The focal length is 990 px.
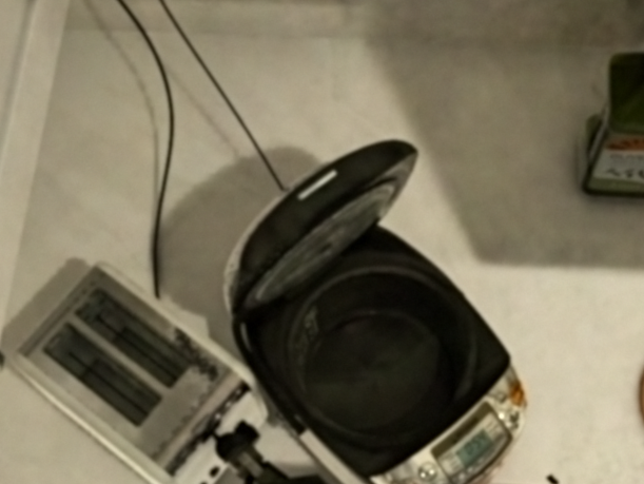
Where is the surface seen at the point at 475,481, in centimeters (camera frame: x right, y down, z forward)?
(16.4, 25.5, 104.4)

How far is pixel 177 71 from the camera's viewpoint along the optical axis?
145.6 centimetres

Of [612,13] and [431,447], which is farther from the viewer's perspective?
[612,13]

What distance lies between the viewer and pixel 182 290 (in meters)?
1.309

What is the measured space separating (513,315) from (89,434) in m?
0.560

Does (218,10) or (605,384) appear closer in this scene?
(605,384)

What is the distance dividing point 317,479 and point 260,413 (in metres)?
0.253

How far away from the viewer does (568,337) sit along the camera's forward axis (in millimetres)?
1259

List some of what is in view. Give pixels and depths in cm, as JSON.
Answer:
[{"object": "green oil bottle", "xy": [616, 160], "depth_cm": 124.4}, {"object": "rice cooker", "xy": [299, 262], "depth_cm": 99.6}]

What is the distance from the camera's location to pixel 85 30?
1494 millimetres

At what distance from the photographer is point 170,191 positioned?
1.373 m

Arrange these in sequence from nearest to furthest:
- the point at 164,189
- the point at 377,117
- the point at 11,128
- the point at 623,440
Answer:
the point at 11,128 < the point at 623,440 < the point at 164,189 < the point at 377,117

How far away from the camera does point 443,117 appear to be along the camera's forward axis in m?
1.405

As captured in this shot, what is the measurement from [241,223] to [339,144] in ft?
0.587

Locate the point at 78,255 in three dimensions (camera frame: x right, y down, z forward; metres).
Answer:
(-0.328, 0.019, 1.337)

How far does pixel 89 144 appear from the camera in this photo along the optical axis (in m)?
1.410

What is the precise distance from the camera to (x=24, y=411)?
1.247 m

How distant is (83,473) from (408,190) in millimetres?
564
